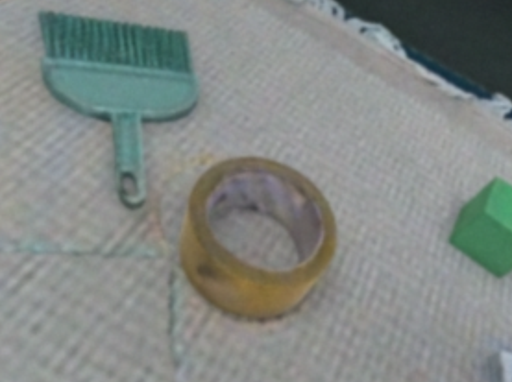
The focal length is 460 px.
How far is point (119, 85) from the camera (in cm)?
36.6
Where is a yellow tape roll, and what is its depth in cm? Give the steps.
Position in the image: (224, 183)
Opposite edges: (219, 308), (290, 168)
Size in the image = √((290 - 219)² + (308 - 168)²) = 157 px
Actual size ≈ 10.6 cm
Distance from the camera = focal length · actual size / size in the image = 460 · 10.6 / 157 = 31.1 cm
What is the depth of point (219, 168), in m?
0.31
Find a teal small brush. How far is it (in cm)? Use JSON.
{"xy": [167, 96], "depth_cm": 37.6}
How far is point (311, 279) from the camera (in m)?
0.28
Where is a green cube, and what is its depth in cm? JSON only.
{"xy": [488, 229], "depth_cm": 37.0}
